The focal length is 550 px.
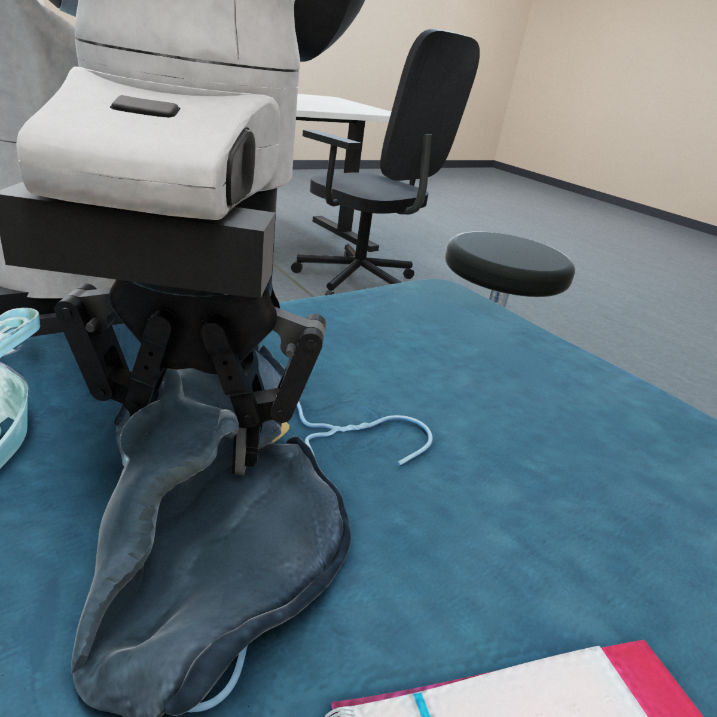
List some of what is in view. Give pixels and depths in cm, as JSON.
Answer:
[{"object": "light blue hanger", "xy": [418, 422], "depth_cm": 46.0}, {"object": "dark grey pouch", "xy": [237, 566], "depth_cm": 28.3}, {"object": "round stool", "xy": [549, 267], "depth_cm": 132.5}]

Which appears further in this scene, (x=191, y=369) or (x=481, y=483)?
(x=481, y=483)

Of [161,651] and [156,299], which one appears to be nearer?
[161,651]

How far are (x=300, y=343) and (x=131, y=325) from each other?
0.09 m

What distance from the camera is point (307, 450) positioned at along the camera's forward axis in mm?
360

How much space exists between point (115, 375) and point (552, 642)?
0.28m

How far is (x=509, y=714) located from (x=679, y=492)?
0.865 feet

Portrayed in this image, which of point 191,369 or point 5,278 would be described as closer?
point 191,369

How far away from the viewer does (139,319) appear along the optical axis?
279 millimetres

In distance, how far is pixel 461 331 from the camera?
64.0cm

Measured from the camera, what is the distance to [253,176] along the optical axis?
0.702 feet

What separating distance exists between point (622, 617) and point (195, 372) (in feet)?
0.98

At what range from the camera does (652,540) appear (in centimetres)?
38.1

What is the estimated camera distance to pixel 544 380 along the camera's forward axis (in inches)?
22.20

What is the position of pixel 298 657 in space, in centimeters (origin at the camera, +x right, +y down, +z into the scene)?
(-3.0, 15.1, 27.7)

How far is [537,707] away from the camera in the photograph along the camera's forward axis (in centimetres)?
25.6

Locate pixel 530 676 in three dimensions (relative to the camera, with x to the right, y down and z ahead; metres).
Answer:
(0.085, 0.157, 0.269)

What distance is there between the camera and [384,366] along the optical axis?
546 millimetres
